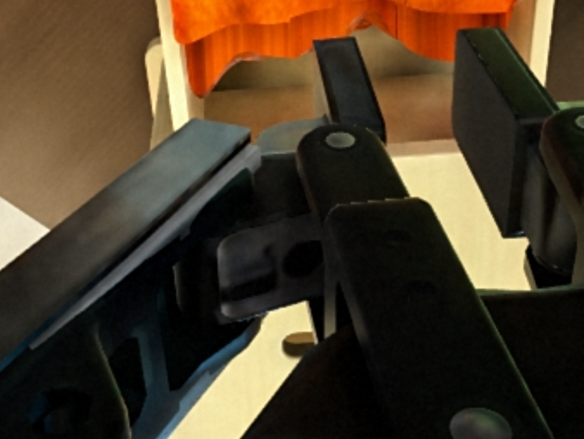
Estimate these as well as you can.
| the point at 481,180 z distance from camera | 15.7 cm |
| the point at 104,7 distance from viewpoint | 35.7 cm |
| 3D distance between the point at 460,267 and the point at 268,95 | 27.3 cm |
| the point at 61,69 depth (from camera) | 37.1 cm |
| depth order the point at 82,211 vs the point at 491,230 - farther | the point at 491,230 |
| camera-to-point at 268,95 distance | 35.9 cm |
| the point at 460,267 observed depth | 9.3 cm |
